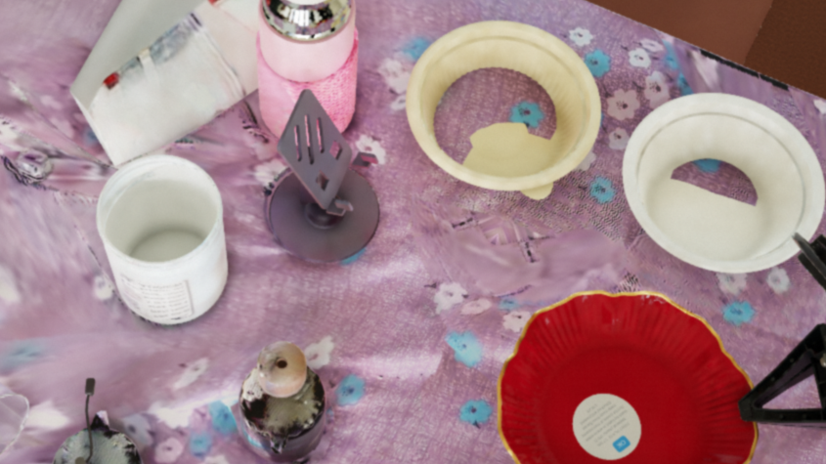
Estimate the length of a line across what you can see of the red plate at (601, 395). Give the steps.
Actual size ≈ 16.7 cm
Edges: (497, 411), (740, 416)
Size in the image = √((740 - 497)² + (416 - 411)²) = 243 px
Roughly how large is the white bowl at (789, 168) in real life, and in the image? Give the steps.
Actual size ≈ 15.5 cm
Edges: (631, 136), (816, 229)
Size in the image = √((816 - 631)² + (229 - 136)²) = 207 px
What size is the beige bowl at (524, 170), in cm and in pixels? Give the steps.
Actual size ≈ 15.2 cm
Edges: (408, 81), (599, 129)
Size in the image = √((599 - 408)² + (129 - 81)²) = 197 px
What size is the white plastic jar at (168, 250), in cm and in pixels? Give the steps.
Actual size ≈ 12.8 cm
Edges: (145, 157), (186, 321)
Size in the image = √((186 - 145)² + (321 - 157)²) = 169 px
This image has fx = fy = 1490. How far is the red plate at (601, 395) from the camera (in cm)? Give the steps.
Depth = focal length · actual size / size in the image = 1490 · 16.7 / 243 = 102.4 cm
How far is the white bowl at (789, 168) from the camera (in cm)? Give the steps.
Depth = focal length · actual size / size in the image = 1490 · 15.5 / 207 = 111.6 cm
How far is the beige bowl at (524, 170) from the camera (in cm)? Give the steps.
Depth = focal length · actual size / size in the image = 1490 · 15.2 / 197 = 115.0 cm
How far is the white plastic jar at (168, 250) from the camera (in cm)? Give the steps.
Depth = focal length · actual size / size in the image = 1490 · 12.8 / 169 = 112.9 cm
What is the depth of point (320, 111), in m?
1.078
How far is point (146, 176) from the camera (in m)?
1.070
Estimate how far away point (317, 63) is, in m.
1.075
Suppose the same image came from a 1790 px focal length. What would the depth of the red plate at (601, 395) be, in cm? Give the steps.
Depth = focal length · actual size / size in the image = 1790 · 16.7 / 243 = 123.0 cm
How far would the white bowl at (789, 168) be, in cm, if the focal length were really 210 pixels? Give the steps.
Depth = focal length · actual size / size in the image = 210 · 15.5 / 207 = 15.7 cm
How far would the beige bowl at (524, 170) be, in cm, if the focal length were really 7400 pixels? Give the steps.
Depth = focal length · actual size / size in the image = 7400 · 15.2 / 197 = 571.0 cm
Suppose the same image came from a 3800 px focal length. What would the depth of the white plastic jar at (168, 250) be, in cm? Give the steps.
Depth = focal length · actual size / size in the image = 3800 · 12.8 / 169 = 287.8 cm
